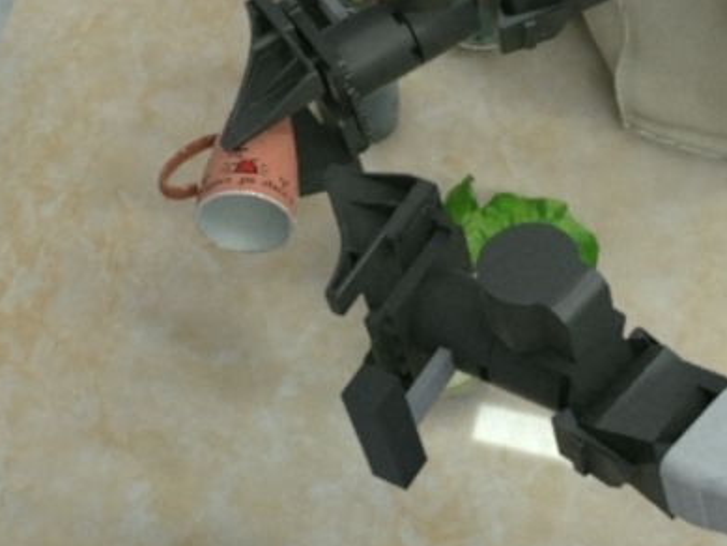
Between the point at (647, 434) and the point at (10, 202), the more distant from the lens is the point at (10, 202).
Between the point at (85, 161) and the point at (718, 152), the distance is 54 centimetres.
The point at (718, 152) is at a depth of 141 centimetres.
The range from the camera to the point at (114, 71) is 145 centimetres.
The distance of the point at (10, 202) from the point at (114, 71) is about 16 centimetres.
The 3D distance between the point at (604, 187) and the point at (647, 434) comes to 52 centimetres.
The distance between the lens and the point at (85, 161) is 141 centimetres.
